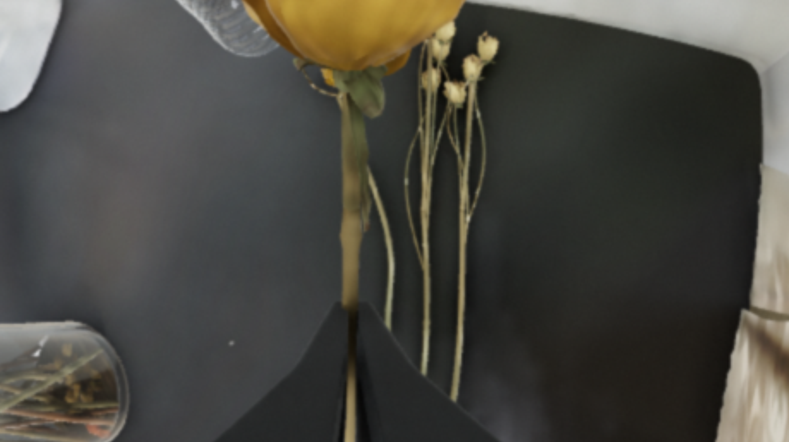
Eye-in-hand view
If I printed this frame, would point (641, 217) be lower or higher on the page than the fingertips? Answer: higher
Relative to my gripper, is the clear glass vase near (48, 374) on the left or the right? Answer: left
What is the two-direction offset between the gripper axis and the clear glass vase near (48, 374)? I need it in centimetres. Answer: left by 17.8 cm; down by 14.3 cm
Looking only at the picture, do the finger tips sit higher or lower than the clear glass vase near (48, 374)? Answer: higher
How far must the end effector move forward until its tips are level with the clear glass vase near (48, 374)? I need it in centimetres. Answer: 8.9 cm
